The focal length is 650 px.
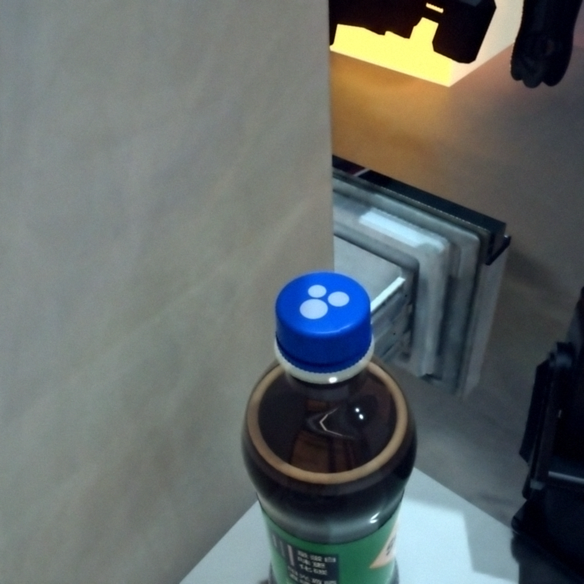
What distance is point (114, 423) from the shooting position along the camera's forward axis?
273 mm

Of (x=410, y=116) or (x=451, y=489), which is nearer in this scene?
(x=451, y=489)

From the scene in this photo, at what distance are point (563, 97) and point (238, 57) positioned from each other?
2531 mm

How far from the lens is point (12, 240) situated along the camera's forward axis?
0.198 meters

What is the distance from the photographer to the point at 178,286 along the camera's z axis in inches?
10.52

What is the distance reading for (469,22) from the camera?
2.028 feet

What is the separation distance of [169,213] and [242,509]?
0.746 feet

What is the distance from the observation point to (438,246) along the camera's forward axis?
2.168 ft

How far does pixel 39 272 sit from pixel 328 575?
0.163m

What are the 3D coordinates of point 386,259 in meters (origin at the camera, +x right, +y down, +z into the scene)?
(0.105, -0.036, 0.720)

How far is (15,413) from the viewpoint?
22.9 centimetres

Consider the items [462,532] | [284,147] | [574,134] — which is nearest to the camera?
[284,147]

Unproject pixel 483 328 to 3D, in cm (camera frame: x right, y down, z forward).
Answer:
(21.9, 4.2, 74.4)

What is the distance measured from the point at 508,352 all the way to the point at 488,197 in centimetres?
64.4

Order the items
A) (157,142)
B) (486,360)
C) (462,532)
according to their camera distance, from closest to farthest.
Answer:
(157,142) → (462,532) → (486,360)

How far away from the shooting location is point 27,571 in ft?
0.884

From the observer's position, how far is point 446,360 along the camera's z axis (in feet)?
2.529

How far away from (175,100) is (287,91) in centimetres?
6.0

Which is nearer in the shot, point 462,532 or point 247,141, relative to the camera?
point 247,141

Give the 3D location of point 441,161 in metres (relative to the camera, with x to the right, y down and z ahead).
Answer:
(0.501, -0.440, 2.194)

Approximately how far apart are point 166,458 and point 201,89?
175 millimetres

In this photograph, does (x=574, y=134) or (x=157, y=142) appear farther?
(x=574, y=134)

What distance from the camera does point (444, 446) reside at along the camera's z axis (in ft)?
4.572
